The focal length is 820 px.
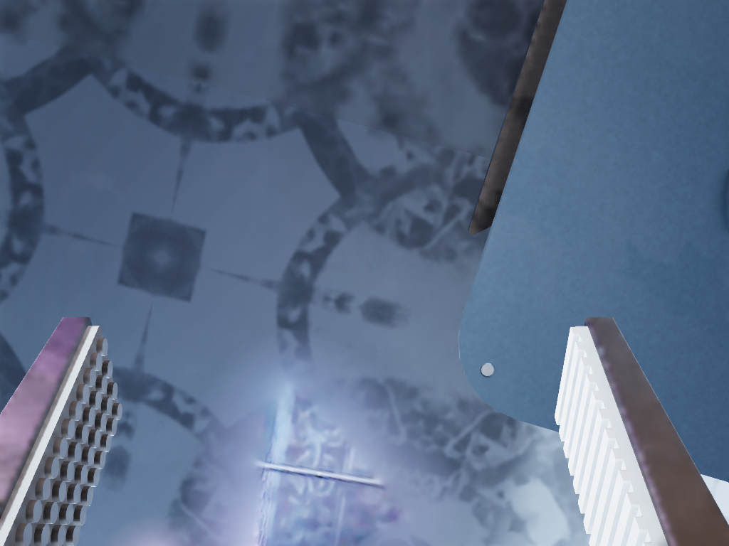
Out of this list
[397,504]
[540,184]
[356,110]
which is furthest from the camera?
[397,504]

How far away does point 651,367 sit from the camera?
708 mm

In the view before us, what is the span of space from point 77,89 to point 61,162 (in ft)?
0.275

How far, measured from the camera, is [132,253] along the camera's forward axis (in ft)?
3.129

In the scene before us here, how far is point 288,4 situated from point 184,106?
16.2 cm

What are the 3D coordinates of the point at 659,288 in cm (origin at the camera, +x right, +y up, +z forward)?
(24.9, -1.4, 69.6)

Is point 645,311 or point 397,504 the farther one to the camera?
point 397,504

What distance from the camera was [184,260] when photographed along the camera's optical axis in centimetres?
95.5

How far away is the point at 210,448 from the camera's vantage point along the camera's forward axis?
0.994 m

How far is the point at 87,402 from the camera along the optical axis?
5.45 inches

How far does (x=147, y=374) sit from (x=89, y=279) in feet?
0.429

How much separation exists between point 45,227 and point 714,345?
71.9 cm

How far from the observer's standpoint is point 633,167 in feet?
2.227

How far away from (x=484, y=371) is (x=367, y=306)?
27.7 cm

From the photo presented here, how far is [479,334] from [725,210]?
8.96 inches

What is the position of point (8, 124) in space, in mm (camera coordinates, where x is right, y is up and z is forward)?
(-402, 167, 929)

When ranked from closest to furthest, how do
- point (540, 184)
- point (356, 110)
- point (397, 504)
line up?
point (540, 184) → point (356, 110) → point (397, 504)

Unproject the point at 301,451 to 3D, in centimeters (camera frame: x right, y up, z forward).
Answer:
(-7.6, -21.6, 99.5)

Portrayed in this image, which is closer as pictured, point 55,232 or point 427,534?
point 55,232

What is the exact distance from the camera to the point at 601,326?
0.469 ft

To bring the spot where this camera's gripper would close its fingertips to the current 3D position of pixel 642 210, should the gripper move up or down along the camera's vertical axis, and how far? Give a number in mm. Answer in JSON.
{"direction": "up", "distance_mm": 63}

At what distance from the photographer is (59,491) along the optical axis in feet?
0.404

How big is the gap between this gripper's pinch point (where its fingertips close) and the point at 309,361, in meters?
0.821

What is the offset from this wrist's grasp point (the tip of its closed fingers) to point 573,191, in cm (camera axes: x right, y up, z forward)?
(17.8, 7.8, 52.1)

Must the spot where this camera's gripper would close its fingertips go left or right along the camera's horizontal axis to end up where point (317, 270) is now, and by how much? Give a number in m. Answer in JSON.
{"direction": "left", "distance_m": 0.050}

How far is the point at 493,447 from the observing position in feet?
3.259
